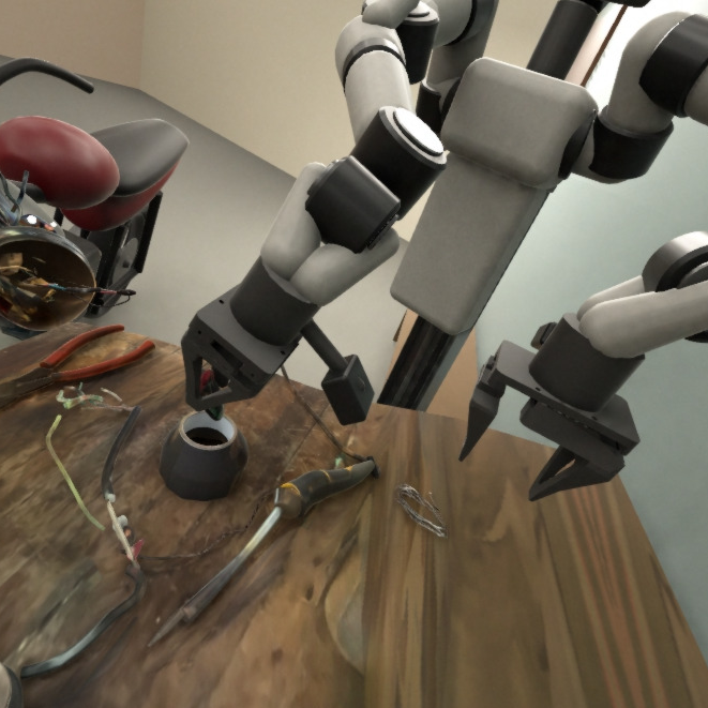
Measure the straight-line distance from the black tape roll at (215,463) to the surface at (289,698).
Roughly 183 mm.
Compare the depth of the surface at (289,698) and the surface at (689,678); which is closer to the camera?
Going with the surface at (289,698).
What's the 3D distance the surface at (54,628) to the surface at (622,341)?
Around 405 mm.
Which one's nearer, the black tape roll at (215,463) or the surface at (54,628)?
Pretty sure it's the surface at (54,628).
